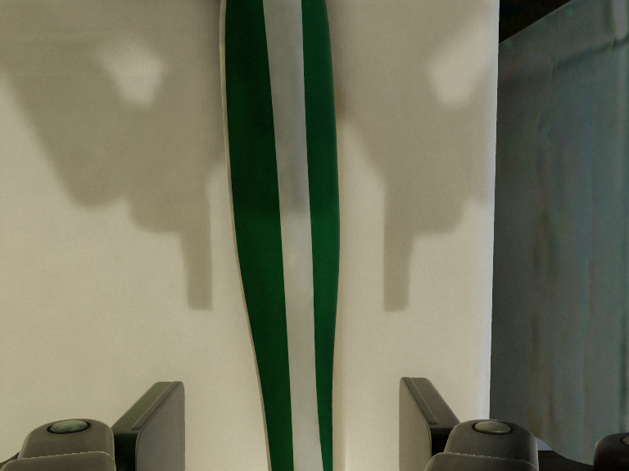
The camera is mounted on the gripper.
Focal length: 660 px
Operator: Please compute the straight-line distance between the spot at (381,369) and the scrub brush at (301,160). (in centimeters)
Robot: 6.8
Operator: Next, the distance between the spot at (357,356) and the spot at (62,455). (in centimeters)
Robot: 11.6
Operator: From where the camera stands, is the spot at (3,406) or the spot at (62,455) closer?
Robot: spot at (62,455)
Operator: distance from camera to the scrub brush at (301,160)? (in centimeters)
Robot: 14.2
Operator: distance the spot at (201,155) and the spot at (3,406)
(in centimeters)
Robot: 8.9
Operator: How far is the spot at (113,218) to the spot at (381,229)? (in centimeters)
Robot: 7.2
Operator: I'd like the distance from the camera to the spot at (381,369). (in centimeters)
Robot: 18.0
